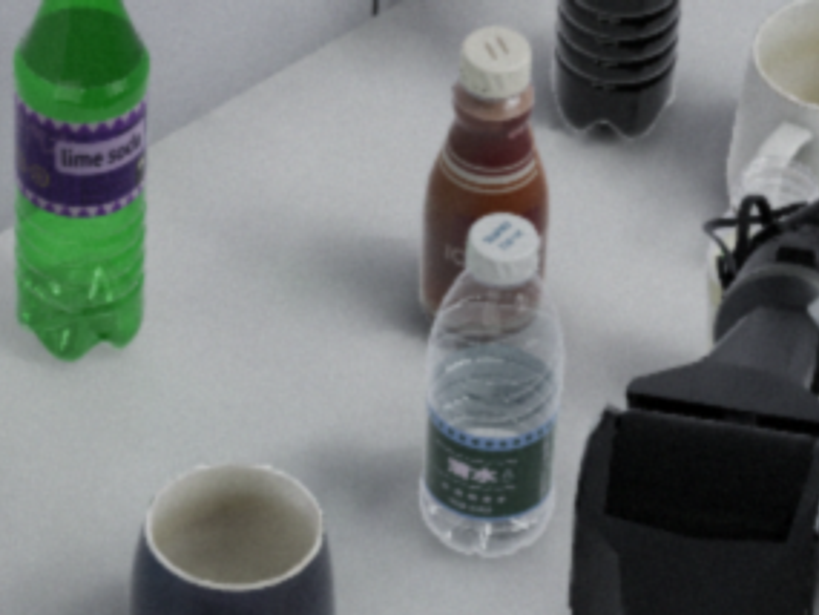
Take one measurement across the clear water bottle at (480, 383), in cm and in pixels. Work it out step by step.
Physical size ≈ 5.9 cm
Edge pixels: (425, 381), (560, 388)
Size in the image = √((560 − 425)² + (388 − 381)²) = 135 px
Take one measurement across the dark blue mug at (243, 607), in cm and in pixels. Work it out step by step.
Physical size ≈ 9.1 cm
Edge pixels: (127, 607), (335, 607)
Size in the image = 335 − 127 = 208 px
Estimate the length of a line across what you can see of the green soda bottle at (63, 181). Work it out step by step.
Physical size ≈ 5.9 cm
Edge pixels: (14, 181), (145, 181)
Size in the image = 145 − 14 = 131 px
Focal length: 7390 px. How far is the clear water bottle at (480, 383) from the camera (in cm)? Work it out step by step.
Distance = focal length × physical size ÷ size in the image = 7390 × 5.9 ÷ 135 = 323.0 cm
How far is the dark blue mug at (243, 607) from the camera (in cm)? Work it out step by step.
Distance = focal length × physical size ÷ size in the image = 7390 × 9.1 ÷ 208 = 323.3 cm
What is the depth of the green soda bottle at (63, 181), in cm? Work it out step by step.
Distance = focal length × physical size ÷ size in the image = 7390 × 5.9 ÷ 131 = 332.8 cm
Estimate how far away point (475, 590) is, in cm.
331.9
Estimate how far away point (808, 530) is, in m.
2.752
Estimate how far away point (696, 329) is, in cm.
344.9
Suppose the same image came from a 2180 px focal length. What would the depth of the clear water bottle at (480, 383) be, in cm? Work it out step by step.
Distance = focal length × physical size ÷ size in the image = 2180 × 5.9 ÷ 135 = 95.3 cm
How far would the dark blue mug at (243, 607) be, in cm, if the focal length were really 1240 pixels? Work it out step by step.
Distance = focal length × physical size ÷ size in the image = 1240 × 9.1 ÷ 208 = 54.2 cm
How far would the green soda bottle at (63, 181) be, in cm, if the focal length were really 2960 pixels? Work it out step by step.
Distance = focal length × physical size ÷ size in the image = 2960 × 5.9 ÷ 131 = 133.3 cm
